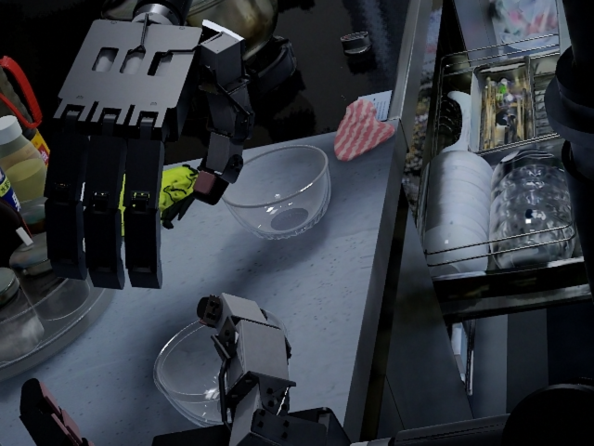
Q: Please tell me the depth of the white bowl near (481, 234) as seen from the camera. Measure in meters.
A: 1.91 meters
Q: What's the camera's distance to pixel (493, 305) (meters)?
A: 1.87 meters
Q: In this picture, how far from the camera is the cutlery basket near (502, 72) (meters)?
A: 2.36 meters
